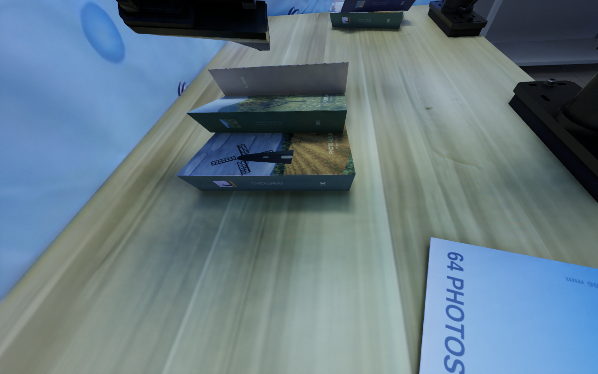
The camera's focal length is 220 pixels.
The scene depth at the spot at x=88, y=82 is 0.257 meters.
The landscape photo album near x=292, y=161 has a depth from the camera of 0.226 meters.
Relative to the camera, the green garden photo album near x=289, y=112 sits at a depth of 0.235 meters.
When the spot at x=589, y=348 and the spot at x=110, y=51 are compared by camera distance, the farther is the spot at x=110, y=51.
The distance between the lens and the spot at x=119, y=7 is 0.152 meters.
